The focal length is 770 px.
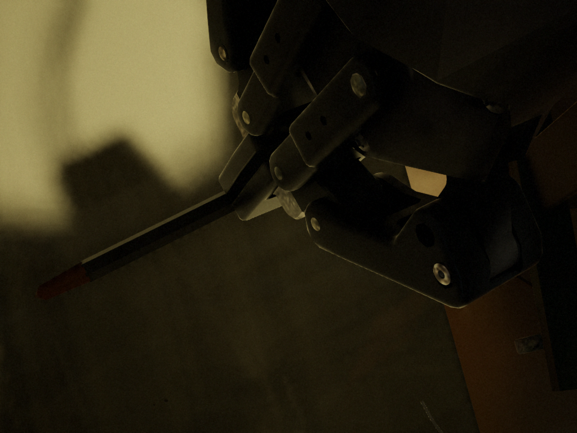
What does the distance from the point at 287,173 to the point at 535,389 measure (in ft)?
3.72

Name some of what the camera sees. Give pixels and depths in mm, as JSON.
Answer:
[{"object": "dark pencil", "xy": [180, 228], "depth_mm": 254}]

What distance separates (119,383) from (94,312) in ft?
0.10

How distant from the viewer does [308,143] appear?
0.622ft

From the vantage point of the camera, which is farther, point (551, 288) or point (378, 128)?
point (551, 288)

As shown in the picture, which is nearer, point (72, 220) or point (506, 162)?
point (506, 162)

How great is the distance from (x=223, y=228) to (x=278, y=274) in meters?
0.03

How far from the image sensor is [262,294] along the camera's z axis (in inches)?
12.12

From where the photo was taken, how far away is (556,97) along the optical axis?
146mm

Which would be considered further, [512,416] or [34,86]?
[512,416]

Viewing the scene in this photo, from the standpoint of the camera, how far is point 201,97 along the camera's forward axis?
1.065 feet

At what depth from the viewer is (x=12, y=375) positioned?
0.29 metres

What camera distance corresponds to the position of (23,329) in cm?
29.8

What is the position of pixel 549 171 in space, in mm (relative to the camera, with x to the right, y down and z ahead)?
(374, -64, 1108)

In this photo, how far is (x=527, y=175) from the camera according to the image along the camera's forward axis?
3.886 feet

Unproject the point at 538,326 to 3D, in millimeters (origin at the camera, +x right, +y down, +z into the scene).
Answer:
(407, 178, 1259)

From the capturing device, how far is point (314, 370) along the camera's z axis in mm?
303

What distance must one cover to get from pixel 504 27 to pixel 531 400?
1212 millimetres
